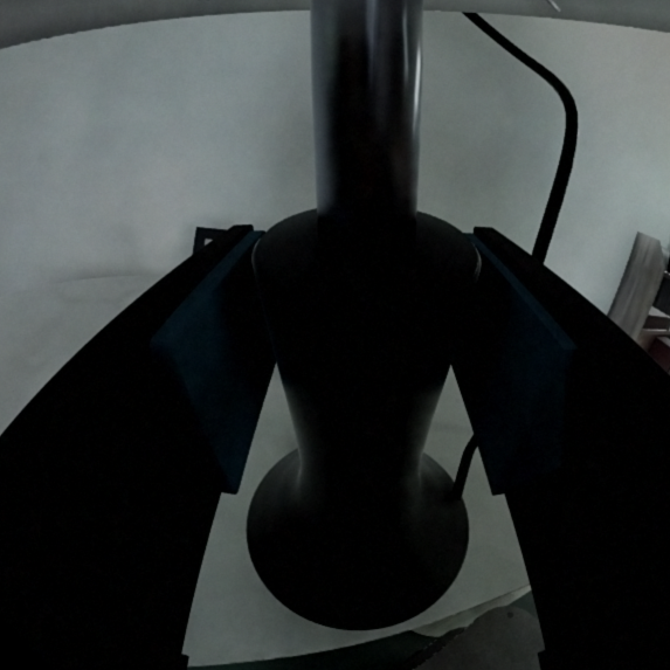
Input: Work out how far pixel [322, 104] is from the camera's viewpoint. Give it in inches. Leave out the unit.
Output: 1.3
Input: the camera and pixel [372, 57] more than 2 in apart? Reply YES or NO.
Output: NO
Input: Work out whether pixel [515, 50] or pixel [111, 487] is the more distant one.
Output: pixel [515, 50]
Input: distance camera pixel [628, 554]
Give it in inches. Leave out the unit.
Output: 0.6
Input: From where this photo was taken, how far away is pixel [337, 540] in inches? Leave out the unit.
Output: 3.6
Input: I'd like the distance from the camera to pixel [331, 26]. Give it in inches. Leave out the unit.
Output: 1.0
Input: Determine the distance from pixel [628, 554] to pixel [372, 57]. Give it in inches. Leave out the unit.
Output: 2.1
